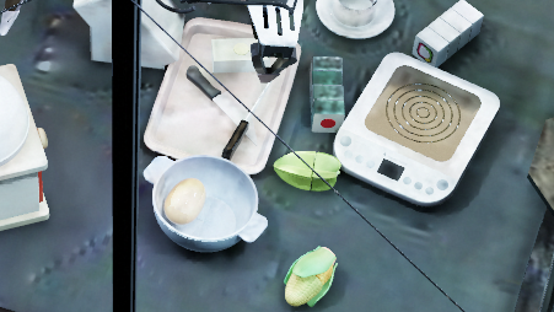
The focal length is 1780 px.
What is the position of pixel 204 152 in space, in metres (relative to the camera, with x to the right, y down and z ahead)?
(-0.086, -0.004, 2.113)

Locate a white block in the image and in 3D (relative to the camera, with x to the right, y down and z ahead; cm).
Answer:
[441, 26], at (20.4, -16.0, 221.0)

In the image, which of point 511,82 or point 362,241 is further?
point 511,82

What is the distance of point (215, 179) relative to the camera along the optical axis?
2069mm

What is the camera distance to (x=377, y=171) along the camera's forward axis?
6.852 feet

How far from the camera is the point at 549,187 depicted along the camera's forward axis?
2.095 metres

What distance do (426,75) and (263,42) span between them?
10.37 inches

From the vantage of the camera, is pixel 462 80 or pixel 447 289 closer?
pixel 447 289

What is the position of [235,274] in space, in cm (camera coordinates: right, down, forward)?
(-4.7, 13.5, 201.9)

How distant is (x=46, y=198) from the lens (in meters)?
2.061

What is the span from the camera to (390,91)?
2.148 meters

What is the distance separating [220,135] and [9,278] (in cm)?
31.5

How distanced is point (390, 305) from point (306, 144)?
239mm

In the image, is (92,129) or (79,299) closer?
(79,299)

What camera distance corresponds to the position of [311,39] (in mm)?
2231

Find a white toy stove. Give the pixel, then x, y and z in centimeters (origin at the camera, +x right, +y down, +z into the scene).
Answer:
(431, 144), at (18.3, -1.4, 210.6)

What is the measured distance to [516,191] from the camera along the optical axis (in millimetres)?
2117

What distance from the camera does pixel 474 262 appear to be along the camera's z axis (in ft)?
6.737

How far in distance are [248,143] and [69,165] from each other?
215 mm
